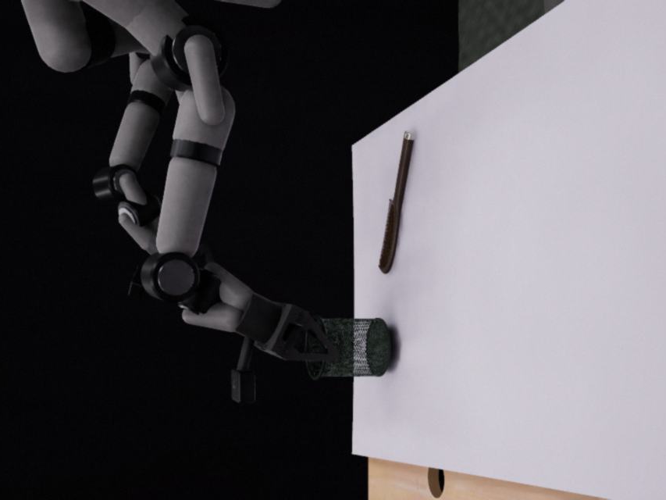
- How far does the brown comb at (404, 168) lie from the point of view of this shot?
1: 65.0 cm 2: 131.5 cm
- 2: 131.5 cm
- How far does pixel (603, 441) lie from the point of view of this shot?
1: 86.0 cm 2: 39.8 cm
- 1: 86.0 cm
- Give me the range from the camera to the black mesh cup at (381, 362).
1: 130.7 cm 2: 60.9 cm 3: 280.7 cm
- 1: 130.7 cm
